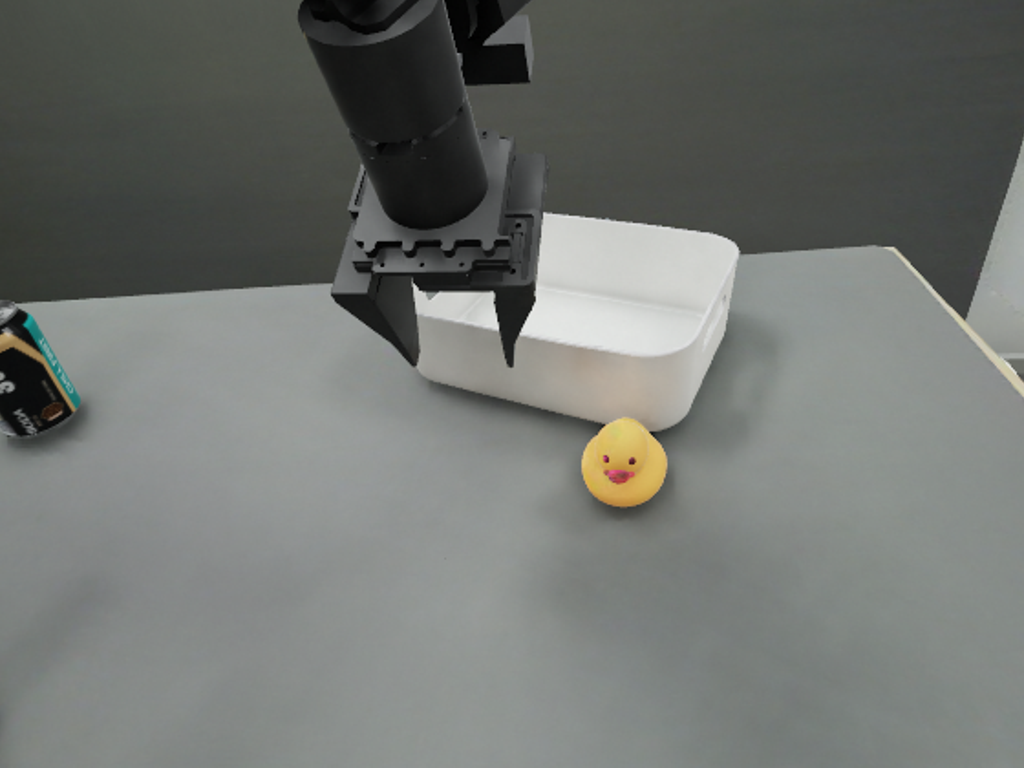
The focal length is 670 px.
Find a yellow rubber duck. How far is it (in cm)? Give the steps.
Pixel: (640, 470)
Edge pixels: (594, 437), (652, 495)
Span in pixels = sqrt((652 - 594)**2 + (495 - 437)**2) = 82 px
Real span ~ 6.1 cm
Distance = focal length * real span / span in pixels = 670 * 6.1 / 82 = 49.8 cm
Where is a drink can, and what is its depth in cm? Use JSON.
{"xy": [15, 339], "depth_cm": 57.6}
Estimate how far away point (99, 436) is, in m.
0.617
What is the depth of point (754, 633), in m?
0.412
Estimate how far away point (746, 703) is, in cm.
37.9
